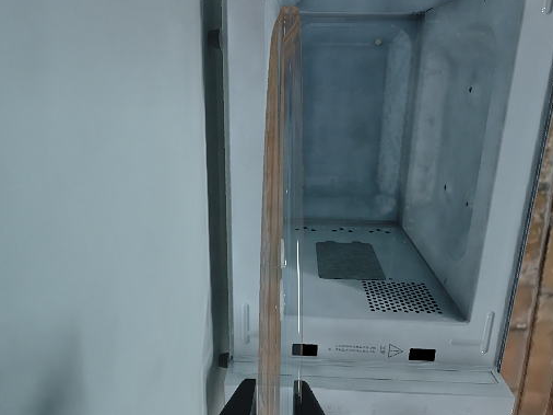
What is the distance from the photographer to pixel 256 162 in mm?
330

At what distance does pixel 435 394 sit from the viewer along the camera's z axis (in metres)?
0.34

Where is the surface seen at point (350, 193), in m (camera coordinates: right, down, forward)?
(0.109, -0.021, 0.618)

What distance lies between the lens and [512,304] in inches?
13.81

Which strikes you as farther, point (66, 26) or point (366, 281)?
point (366, 281)

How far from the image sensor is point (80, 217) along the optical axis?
0.14 metres

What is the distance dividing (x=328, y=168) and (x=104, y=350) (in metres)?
0.48

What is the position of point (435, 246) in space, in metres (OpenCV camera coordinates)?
(0.173, 0.043, 0.455)

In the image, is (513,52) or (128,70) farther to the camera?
(513,52)

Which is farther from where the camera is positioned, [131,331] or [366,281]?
[366,281]

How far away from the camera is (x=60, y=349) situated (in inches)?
5.33

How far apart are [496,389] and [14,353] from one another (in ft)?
1.20

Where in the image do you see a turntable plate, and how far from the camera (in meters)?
(286, 360), 0.087 meters

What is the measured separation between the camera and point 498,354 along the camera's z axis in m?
0.37

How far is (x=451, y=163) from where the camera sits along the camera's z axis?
48.1 centimetres

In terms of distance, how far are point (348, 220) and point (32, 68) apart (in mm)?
524

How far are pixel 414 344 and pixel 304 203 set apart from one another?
11.45 inches

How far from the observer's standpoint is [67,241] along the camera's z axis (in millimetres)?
137
